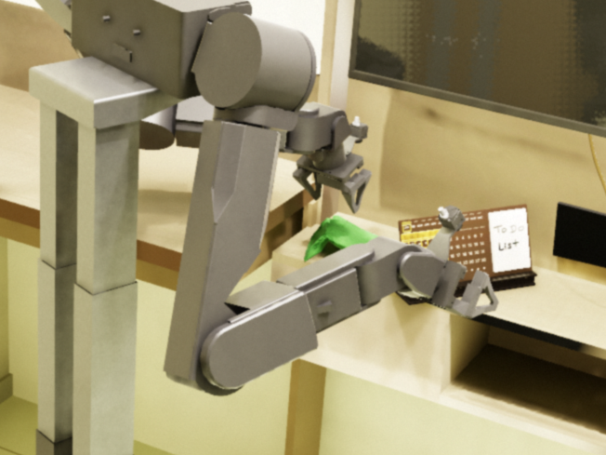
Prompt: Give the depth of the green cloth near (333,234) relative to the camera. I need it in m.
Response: 2.67

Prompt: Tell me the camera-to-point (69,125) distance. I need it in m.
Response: 2.05

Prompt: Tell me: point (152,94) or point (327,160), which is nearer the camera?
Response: point (152,94)

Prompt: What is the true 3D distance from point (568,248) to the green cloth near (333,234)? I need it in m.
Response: 0.41

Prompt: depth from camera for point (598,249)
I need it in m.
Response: 2.63

